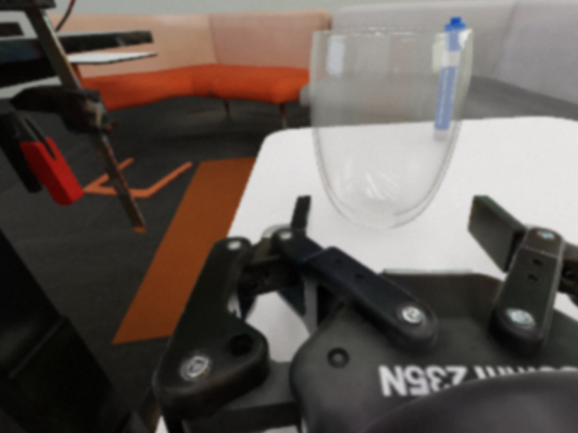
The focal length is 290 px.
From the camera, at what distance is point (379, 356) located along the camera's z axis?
70mm

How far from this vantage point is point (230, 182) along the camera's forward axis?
5.332ft

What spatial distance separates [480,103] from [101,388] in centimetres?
134.4

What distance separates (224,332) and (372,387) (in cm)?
3.6

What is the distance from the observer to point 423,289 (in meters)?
0.086

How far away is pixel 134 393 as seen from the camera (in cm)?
79.6

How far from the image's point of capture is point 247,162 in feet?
5.984

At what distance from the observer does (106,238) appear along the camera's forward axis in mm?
1325

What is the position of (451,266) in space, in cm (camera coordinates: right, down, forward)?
(9.5, 2.6, 15.7)

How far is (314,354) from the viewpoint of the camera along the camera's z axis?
7.2cm

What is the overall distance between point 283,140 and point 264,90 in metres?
1.407

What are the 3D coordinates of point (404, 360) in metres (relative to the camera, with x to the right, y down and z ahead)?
(0.028, 0.032, 0.068)

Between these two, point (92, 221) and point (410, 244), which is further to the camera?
point (92, 221)

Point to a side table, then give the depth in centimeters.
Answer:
[75, 62], 125.6 centimeters

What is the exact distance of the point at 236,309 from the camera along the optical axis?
9.8 cm

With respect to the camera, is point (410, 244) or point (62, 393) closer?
point (410, 244)

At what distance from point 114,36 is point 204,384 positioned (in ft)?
1.374

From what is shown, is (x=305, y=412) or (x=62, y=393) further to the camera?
(x=62, y=393)

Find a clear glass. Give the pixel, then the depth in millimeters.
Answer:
(390, 103), 121 millimeters
